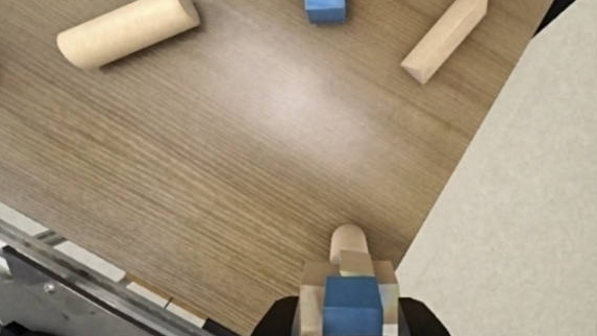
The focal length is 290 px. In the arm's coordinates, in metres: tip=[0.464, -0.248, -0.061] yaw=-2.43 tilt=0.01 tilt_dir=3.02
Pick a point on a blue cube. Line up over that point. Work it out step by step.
Blue cube: at (330, 0)
Spot straight below the gripper: (347, 298)
Offset right in the picture ≈ -0.012 m
Offset up in the picture ≈ 0.193 m
Picture right, in the arm's axes = (cos(yaw), sin(yaw)) = (cos(-2.43), sin(-2.43)) = (-0.757, -0.653)
Picture up, in the arm's axes = (-sin(yaw), cos(yaw)) = (0.653, -0.757)
Move = offset right × picture right + offset up × picture up = -0.012 × (-0.757, -0.653) + 0.193 × (0.653, -0.757) = (0.135, -0.138) m
New position = tip + move = (0.464, -0.248) + (0.135, -0.138) = (0.599, -0.386) m
Length of the move = √(0.135² + (-0.138)²) = 0.193 m
Lined up already (within 0.02 m)? 0.193 ≥ 0.02, so no
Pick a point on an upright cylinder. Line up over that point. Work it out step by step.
Upright cylinder: at (346, 236)
Spot straight below the gripper: (347, 298)
Offset right in the picture ≈ 0.000 m
Offset up in the picture ≈ 0.016 m
Picture right, in the arm's axes = (cos(yaw), sin(yaw)) = (cos(-2.43), sin(-2.43)) = (-0.757, -0.653)
Picture up, in the arm's axes = (-sin(yaw), cos(yaw)) = (0.653, -0.757)
Move = offset right × picture right + offset up × picture up = 0.000 × (-0.757, -0.653) + 0.016 × (0.653, -0.757) = (0.010, -0.012) m
New position = tip + move = (0.464, -0.248) + (0.010, -0.012) = (0.474, -0.260) m
Length of the move = √(0.010² + (-0.012)²) = 0.016 m
Lined up already (within 0.02 m)? 0.016 < 0.02, so yes
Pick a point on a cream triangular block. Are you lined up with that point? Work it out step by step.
Cream triangular block: at (429, 60)
Spot straight below the gripper: (347, 298)
Offset right in the picture ≈ 0.064 m
Offset up in the picture ≈ 0.152 m
Picture right, in the arm's axes = (cos(yaw), sin(yaw)) = (cos(-2.43), sin(-2.43)) = (-0.757, -0.653)
Picture up, in the arm's axes = (-sin(yaw), cos(yaw)) = (0.653, -0.757)
Move = offset right × picture right + offset up × picture up = 0.064 × (-0.757, -0.653) + 0.152 × (0.653, -0.757) = (0.051, -0.157) m
New position = tip + move = (0.464, -0.248) + (0.051, -0.157) = (0.515, -0.405) m
Length of the move = √(0.051² + (-0.157)²) = 0.165 m
Lined up (within 0.02 m)? 0.165 ≥ 0.02, so no
